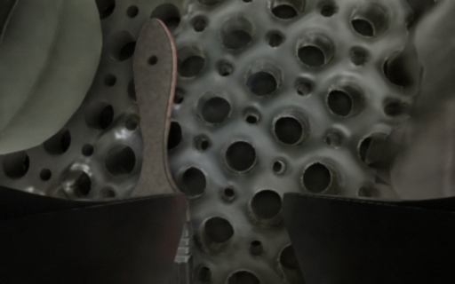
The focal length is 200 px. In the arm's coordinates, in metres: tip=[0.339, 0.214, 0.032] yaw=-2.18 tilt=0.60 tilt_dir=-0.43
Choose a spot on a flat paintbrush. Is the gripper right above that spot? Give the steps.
Flat paintbrush: at (155, 120)
Where the gripper would land: (238, 189)
Error right in the image ≈ -0.053 m
Error up in the image ≈ 0.045 m
Image right, in the arm's axes = (cos(yaw), sin(yaw)) = (cos(-2.18), sin(-2.18)) = (-0.572, -0.820)
Image up, in the arm's axes = (-sin(yaw), cos(yaw)) = (0.820, -0.572)
Move = error right × image right + error up × image up = -0.053 × (-0.572, -0.820) + 0.045 × (0.820, -0.572) = (0.067, 0.018) m
Goal = tip + move = (0.339, 0.214) + (0.067, 0.018) = (0.406, 0.232) m
Distance to move = √(0.067² + 0.018²) = 0.069 m
Lined up (within 0.02 m)? 0.069 ≥ 0.02, so no
